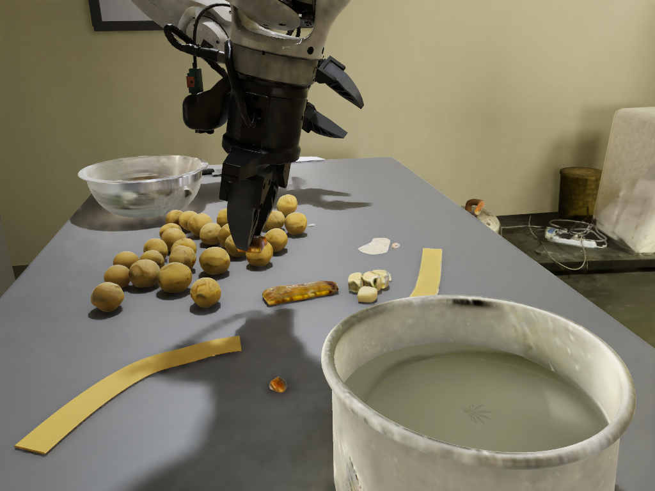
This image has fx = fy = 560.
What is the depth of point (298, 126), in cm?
50.4
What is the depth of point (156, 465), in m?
0.38
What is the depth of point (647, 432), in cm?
40.6
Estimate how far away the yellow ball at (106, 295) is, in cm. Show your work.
True span ≈ 3.1 cm
Edge pixels: (94, 288), (120, 304)
Apparent span = sqrt((120 - 94)^2 + (304 - 288)^2) = 31 px
Distance = focal length * true span / apparent span = 560 * 3.1 / 31 = 56.0 cm
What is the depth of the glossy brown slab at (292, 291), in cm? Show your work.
True span ≈ 8.5 cm
Edge pixels: (263, 297), (337, 284)
Apparent span = sqrt((337 - 263)^2 + (297 - 284)^2) = 75 px
Distance = focal length * true span / apparent span = 560 * 8.5 / 75 = 63.5 cm
